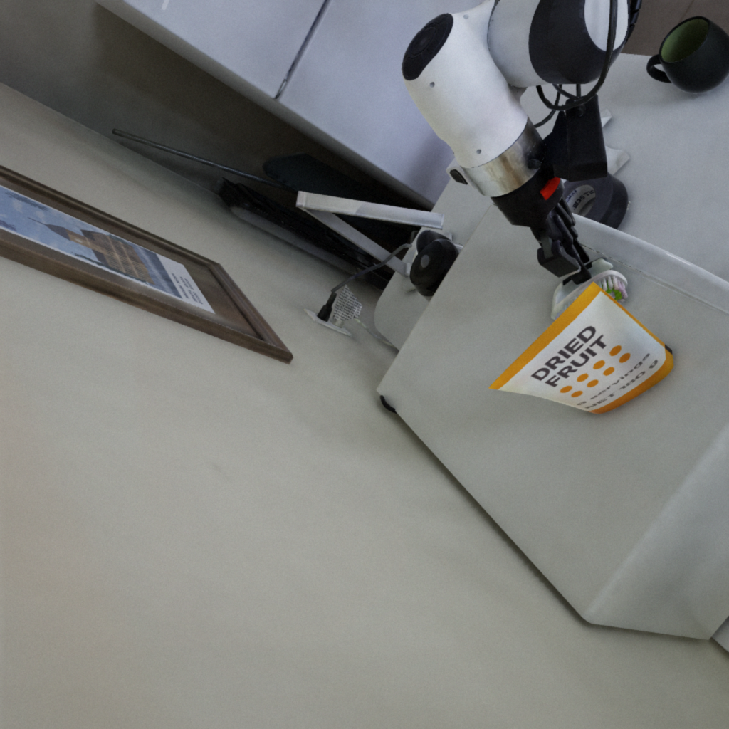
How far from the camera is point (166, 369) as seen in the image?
2.439 feet

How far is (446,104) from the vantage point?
0.647 meters

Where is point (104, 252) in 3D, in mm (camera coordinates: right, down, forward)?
(-416, -179, 1039)

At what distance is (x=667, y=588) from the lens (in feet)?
2.461

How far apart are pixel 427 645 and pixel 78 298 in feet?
1.894

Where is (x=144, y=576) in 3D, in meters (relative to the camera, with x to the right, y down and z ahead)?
(-0.140, 0.134, 0.412)

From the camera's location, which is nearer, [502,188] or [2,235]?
[502,188]

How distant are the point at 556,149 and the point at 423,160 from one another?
1660 mm

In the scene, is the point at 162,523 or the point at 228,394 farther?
the point at 228,394

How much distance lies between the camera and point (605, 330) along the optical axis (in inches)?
25.52

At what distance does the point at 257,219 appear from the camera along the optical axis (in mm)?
2486

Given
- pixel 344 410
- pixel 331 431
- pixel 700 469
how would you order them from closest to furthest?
pixel 700 469
pixel 331 431
pixel 344 410

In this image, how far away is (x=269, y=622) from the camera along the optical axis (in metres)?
0.436

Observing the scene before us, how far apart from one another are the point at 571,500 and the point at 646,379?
6.58 inches

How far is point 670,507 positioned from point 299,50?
177.5cm

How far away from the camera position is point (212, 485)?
0.560m

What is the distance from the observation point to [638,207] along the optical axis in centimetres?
120.3
